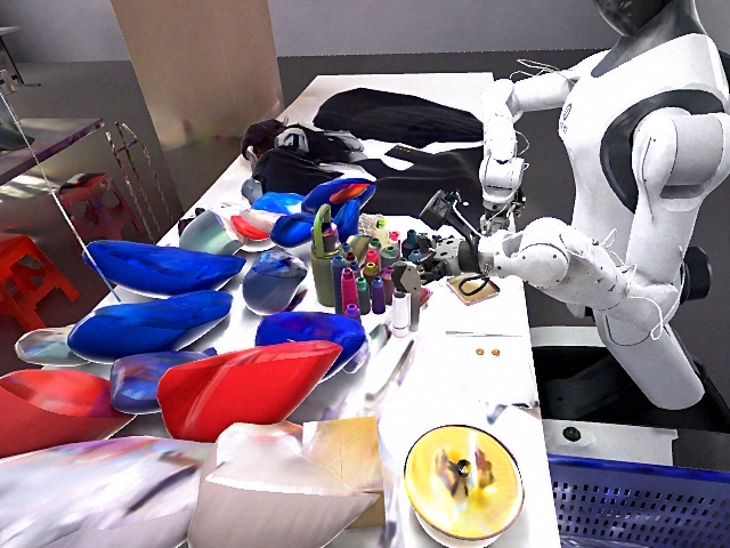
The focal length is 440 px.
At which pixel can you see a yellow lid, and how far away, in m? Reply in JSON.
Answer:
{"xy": [465, 480], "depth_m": 0.723}

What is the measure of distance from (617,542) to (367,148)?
68.11 inches

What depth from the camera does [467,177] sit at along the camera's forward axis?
1.707 metres

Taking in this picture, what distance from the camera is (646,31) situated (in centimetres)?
81.6

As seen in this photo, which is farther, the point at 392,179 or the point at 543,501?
the point at 392,179

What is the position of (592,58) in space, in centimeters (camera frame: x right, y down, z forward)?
(56.4, -53.3, 110.2)

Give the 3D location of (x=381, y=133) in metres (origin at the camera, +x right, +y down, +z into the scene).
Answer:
(0.081, -0.686, 2.168)

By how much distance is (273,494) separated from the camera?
0.656 meters

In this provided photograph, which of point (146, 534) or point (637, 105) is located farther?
point (637, 105)

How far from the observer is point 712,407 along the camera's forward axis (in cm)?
147.1

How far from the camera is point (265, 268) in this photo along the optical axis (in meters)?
1.108

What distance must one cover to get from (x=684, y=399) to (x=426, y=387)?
80.4 centimetres

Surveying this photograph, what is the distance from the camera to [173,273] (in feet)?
3.954

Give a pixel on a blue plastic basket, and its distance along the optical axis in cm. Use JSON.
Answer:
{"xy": [580, 472], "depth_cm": 117.7}

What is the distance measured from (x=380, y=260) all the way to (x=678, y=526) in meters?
1.093

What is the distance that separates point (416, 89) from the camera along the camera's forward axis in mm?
2790

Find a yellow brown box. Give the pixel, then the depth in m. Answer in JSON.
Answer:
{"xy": [325, 446], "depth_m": 0.759}

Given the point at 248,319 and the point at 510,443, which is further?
the point at 248,319

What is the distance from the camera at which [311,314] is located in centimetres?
104.0

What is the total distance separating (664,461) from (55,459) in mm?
1470
